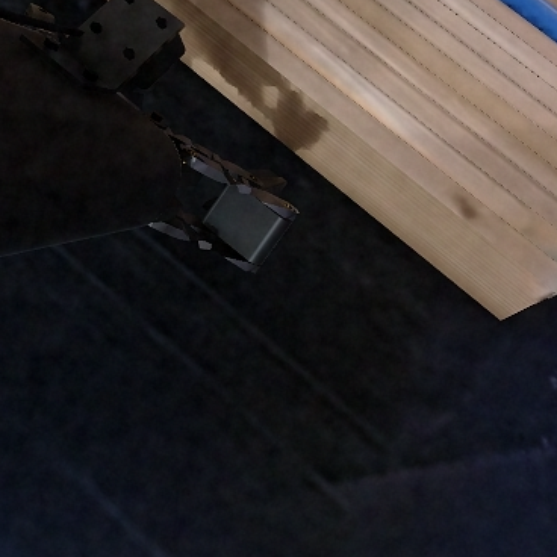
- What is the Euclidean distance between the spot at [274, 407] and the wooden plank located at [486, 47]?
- 27.3 cm.
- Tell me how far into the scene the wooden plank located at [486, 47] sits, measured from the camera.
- 36.3 cm.
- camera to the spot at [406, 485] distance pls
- 34.0 cm.
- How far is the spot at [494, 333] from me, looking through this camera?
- 37.4 cm.
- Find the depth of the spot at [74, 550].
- 31.3 cm.
